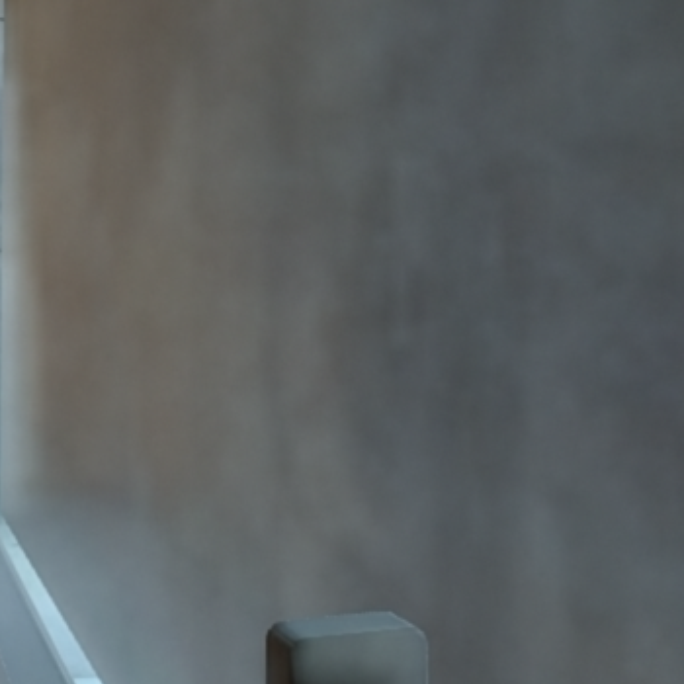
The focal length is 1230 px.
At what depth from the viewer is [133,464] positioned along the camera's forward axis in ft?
1.85

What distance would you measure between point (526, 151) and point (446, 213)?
36 millimetres

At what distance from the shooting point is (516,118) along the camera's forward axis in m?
0.24

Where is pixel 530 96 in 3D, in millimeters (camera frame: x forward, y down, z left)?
(236, -47, -36)

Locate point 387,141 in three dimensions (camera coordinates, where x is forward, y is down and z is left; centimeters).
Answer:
(29.8, -4.9, -1.1)

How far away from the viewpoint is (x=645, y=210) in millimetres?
202

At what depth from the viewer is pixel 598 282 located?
8.47 inches

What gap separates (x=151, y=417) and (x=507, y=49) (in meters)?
0.32

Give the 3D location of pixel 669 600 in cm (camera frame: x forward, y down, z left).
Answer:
(19.8, 4.1, -5.2)

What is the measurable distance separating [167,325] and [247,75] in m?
0.14

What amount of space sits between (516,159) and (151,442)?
324mm

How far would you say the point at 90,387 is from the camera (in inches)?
26.11

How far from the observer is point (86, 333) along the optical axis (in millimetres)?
673

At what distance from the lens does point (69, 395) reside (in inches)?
28.62

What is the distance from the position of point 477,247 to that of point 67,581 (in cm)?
54.2

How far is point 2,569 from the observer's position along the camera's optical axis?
884 mm

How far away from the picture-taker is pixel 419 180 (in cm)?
28.2

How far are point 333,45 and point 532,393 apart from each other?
136mm
